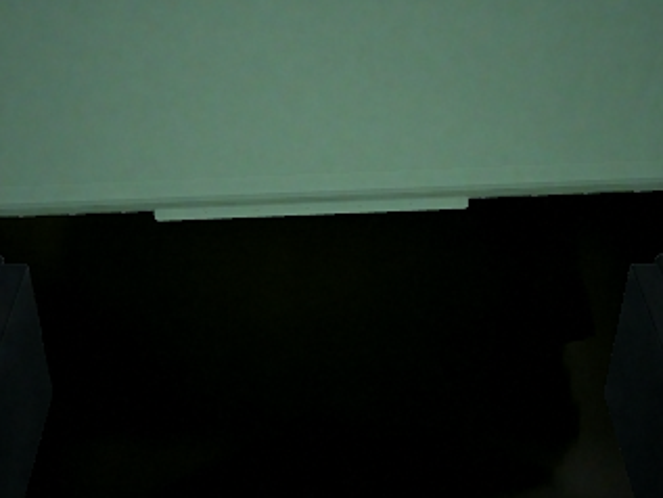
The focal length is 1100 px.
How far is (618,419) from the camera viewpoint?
0.140 metres

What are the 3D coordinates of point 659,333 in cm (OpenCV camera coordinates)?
(3.6, 0.9, 12.3)

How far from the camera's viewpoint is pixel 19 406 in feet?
0.425

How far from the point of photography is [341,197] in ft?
0.443

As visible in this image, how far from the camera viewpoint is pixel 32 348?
0.442ft

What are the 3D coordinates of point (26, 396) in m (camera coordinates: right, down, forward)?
(-0.036, 0.018, 0.132)

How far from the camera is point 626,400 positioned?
13.6 cm

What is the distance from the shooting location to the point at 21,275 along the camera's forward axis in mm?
130

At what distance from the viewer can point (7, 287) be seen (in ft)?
0.421

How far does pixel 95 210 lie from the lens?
135 millimetres

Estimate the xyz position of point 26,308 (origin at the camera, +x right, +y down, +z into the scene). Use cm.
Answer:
(-3.6, 0.7, 13.2)

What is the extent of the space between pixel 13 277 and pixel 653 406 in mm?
75

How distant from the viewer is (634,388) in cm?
13.2
